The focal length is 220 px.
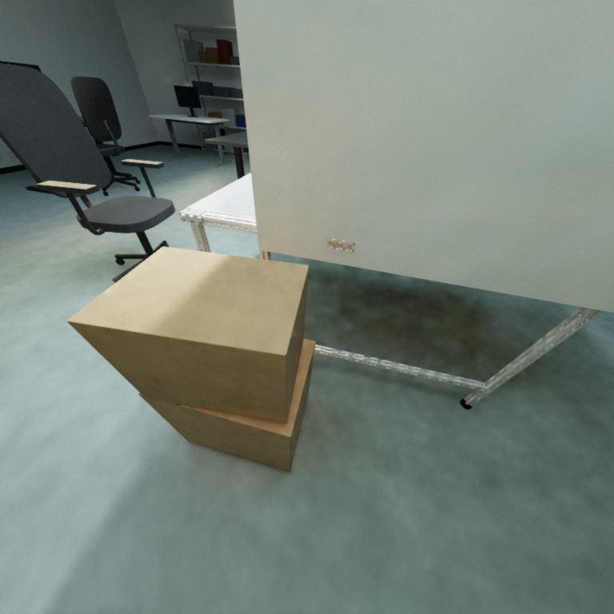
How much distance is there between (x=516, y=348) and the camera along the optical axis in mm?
1401

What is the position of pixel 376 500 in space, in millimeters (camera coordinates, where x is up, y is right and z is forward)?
(-729, 264, 827)

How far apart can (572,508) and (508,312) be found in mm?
1206

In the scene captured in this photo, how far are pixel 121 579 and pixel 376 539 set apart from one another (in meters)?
0.803

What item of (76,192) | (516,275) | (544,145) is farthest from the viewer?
(76,192)

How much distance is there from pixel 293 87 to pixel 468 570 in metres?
1.450

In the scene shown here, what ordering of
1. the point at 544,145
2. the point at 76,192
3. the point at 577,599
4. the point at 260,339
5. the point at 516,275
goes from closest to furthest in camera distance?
the point at 260,339 → the point at 544,145 → the point at 516,275 → the point at 577,599 → the point at 76,192

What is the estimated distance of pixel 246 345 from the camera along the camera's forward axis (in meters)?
0.373

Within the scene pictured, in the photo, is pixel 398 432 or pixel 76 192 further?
pixel 76 192

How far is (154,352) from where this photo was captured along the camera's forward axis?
1.382ft

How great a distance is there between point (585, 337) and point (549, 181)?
1.815m

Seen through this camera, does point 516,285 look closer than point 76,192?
Yes

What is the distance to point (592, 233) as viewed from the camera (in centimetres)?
50.5

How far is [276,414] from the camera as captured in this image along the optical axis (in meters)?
0.547

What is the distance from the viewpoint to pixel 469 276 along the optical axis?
2.091ft

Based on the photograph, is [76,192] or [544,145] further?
[76,192]

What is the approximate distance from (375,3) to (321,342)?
122.1cm

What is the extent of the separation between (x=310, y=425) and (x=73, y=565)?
2.762 feet

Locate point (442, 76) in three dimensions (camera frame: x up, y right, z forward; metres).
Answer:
(0.423, 0.249, 0.402)

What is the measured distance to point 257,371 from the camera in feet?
1.354

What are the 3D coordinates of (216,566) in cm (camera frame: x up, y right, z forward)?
(-81.6, -28.5, 69.0)

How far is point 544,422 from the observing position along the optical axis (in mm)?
1074

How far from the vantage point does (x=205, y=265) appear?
0.538m
